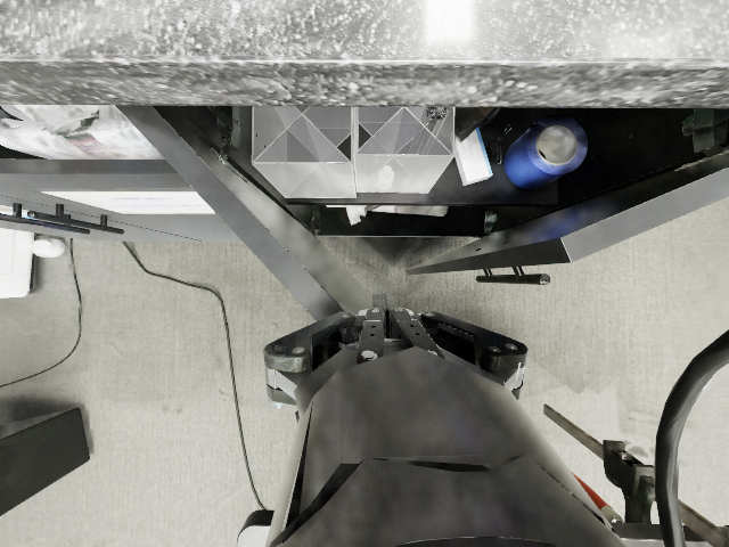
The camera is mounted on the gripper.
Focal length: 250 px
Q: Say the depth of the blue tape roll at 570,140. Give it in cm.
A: Close to 45.4 centimeters.
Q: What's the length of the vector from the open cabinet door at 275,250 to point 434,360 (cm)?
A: My estimate is 14.0 centimeters.
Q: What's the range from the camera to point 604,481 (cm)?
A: Point 604,481 sits about 97.2 centimeters away.
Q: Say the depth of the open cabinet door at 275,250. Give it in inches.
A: 6.8 inches, roughly.
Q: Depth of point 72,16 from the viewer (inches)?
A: Estimated at 5.4 inches.
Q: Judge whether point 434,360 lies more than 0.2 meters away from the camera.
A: Nope.
